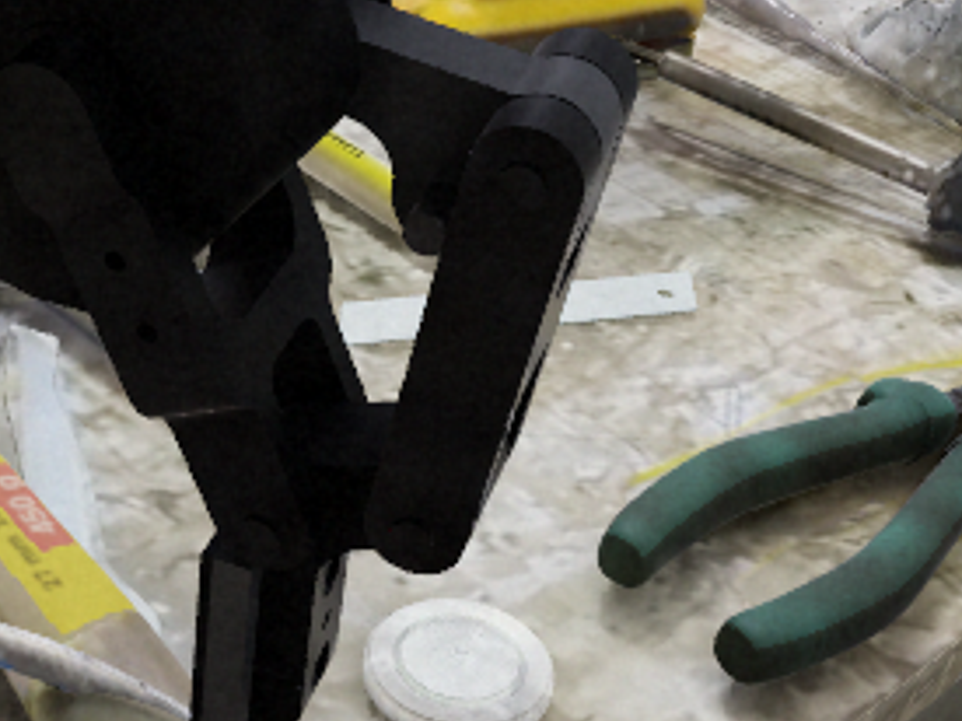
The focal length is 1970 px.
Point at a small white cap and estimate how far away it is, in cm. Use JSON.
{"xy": [456, 698], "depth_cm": 39.5}
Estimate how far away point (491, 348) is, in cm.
20.4
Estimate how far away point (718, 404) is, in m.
0.495
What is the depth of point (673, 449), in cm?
47.8
